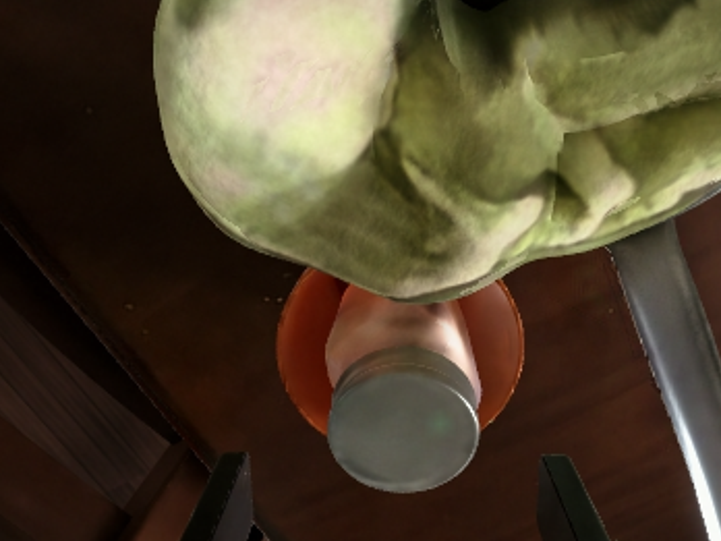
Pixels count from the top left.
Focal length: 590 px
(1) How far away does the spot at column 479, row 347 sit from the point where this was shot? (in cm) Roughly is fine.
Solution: 22 centimeters
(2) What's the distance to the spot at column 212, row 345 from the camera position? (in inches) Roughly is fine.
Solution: 11 inches
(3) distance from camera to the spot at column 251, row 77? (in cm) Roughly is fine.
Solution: 12 centimeters
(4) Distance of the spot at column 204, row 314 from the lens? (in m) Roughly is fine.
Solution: 0.27 meters
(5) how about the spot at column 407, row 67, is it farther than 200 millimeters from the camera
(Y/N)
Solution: N
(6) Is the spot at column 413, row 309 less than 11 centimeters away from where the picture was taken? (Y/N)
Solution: N
